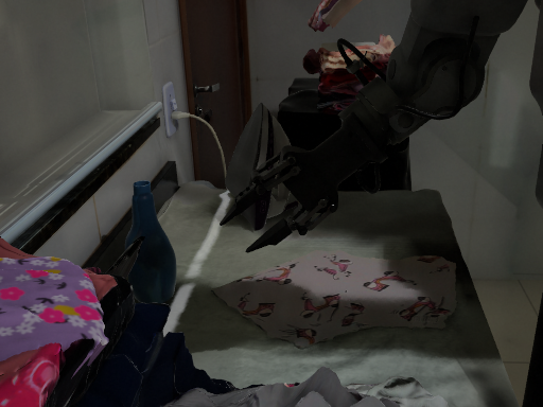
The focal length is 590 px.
Measured point to point, the lilac floral garment @ <72, 304> and the white wall socket @ <168, 111> are 0.93 meters apart.
Measured point to point, the folded garment @ <21, 359> and the pale pink printed garment @ <296, 293> are 0.60 meters apart.
Measured point to point, the spot at pixel <528, 242> and the spot at pixel <207, 307> are 2.03 meters apart.
Measured point to point, the spot at pixel <224, 240> and the spot at pixel <521, 239> are 1.83 meters apart.
Measured point to point, the spot at pixel <517, 375> and the spot at pixel <528, 181> are 0.83 meters apart.
